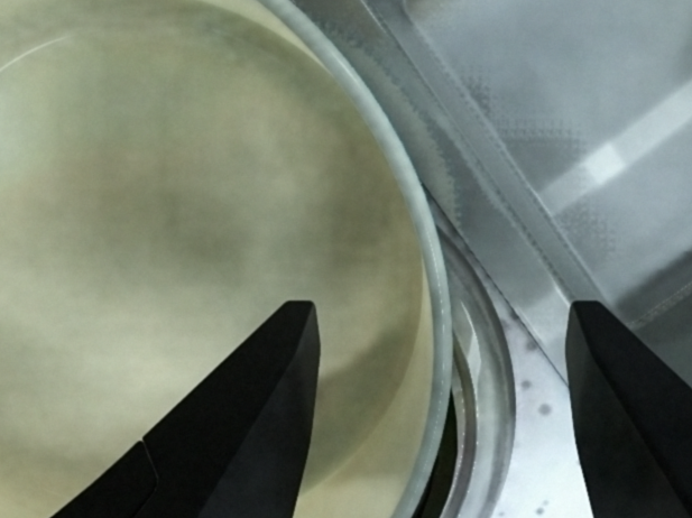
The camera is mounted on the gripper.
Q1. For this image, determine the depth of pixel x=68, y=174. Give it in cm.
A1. Approximately 16.1cm

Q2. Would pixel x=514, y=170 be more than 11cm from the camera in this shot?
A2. Yes

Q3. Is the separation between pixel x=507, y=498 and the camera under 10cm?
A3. No

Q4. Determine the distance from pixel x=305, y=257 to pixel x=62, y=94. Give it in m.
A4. Approximately 0.061m

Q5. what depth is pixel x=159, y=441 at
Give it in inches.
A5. Approximately 3.1in

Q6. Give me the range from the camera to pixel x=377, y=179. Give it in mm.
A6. Approximately 154mm

